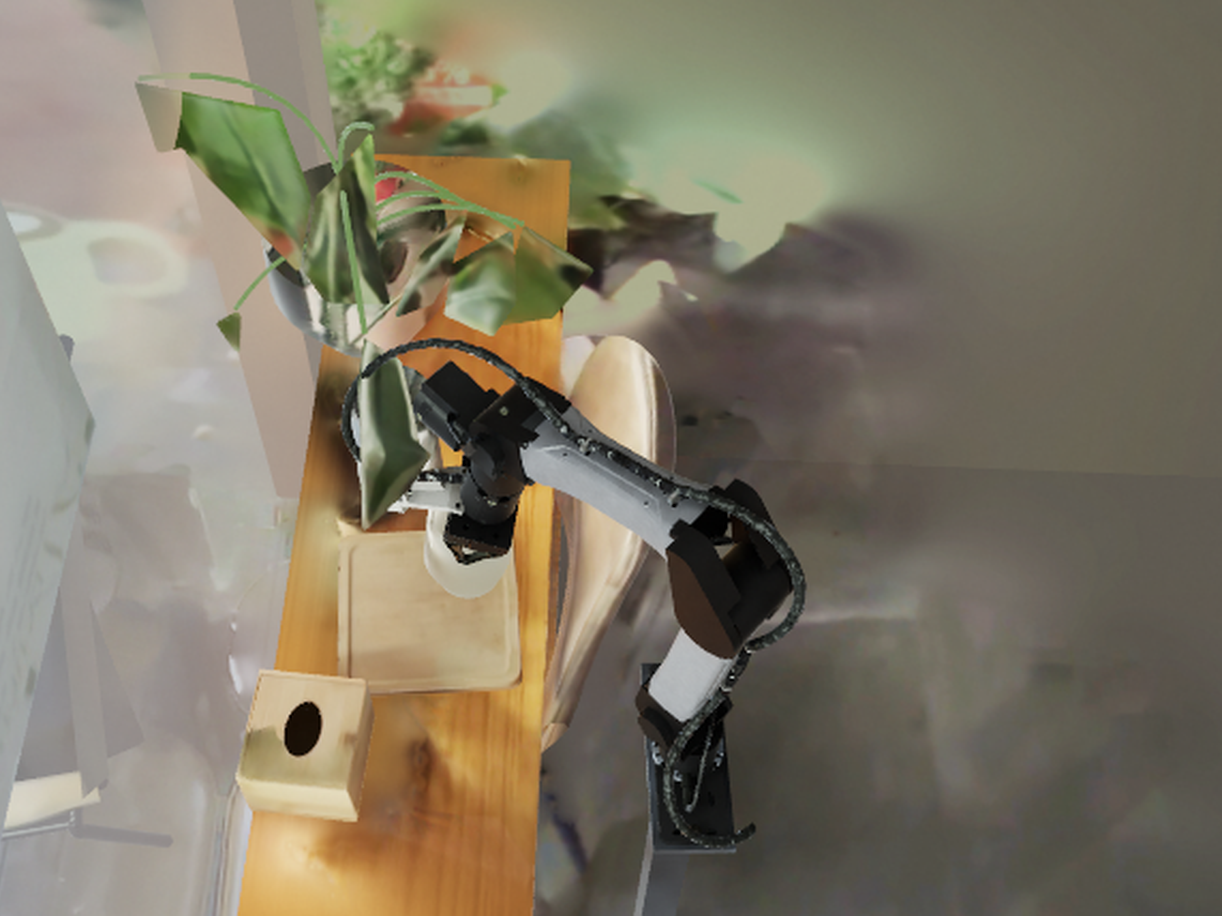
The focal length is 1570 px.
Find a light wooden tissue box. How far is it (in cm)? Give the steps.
Pixel: (309, 769)
Edge pixels: (297, 815), (313, 674)
Span in the image = √((313 - 297)² + (815 - 674)²) = 142 px
Physical span ≈ 14.6 cm
Distance from the camera = focal length · physical span / span in the image = 1570 · 14.6 / 142 = 161.4 cm
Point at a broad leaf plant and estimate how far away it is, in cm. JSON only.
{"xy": [319, 225], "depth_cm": 157.8}
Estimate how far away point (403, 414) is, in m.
1.39
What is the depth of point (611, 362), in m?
1.83
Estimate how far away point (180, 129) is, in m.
1.56
